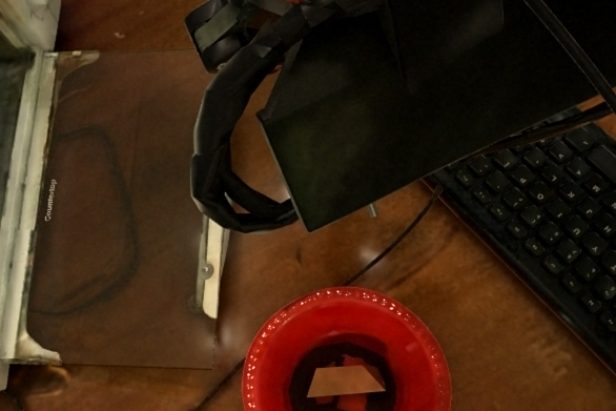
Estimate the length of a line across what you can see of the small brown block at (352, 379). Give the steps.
True size: about 5.5 cm
Opposite edges: (311, 382), (381, 377)
Apparent size = sqrt((381 - 311)^2 + (382 - 377)^2) = 70 px
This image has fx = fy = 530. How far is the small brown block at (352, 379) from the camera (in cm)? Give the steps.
Depth = focal length * true size / apparent size = 530 * 5.5 / 70 = 41.6 cm
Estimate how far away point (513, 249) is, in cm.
41.7
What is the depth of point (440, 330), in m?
0.428
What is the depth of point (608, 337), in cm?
39.7
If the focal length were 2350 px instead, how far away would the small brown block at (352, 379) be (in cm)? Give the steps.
Depth = focal length * true size / apparent size = 2350 * 5.5 / 70 = 184.6 cm
